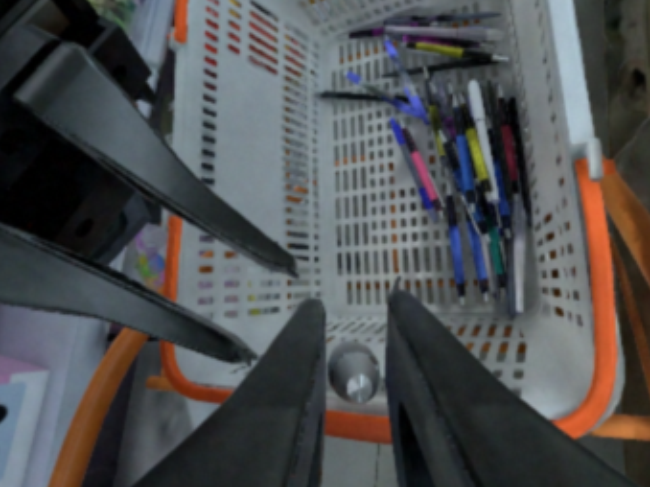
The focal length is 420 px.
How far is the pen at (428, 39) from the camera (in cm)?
54.2
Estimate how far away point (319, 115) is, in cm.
58.7
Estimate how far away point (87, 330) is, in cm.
76.3
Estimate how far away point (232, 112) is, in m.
0.46
